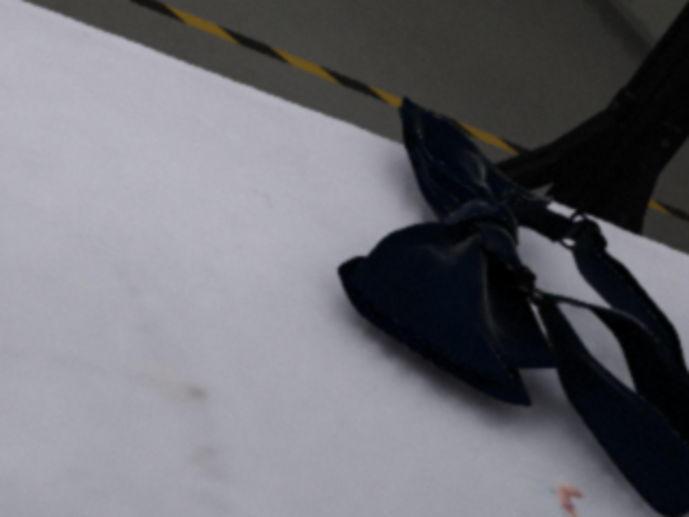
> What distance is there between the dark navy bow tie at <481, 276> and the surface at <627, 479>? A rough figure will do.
2 inches
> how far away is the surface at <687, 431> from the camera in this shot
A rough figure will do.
11 inches
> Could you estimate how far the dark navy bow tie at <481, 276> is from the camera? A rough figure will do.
12 inches
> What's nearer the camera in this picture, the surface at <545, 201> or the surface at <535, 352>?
the surface at <535, 352>
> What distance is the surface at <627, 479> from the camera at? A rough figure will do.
11 inches
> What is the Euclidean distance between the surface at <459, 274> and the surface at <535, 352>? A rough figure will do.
1 inch
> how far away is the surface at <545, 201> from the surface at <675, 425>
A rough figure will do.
3 inches
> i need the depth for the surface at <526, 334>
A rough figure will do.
12 inches
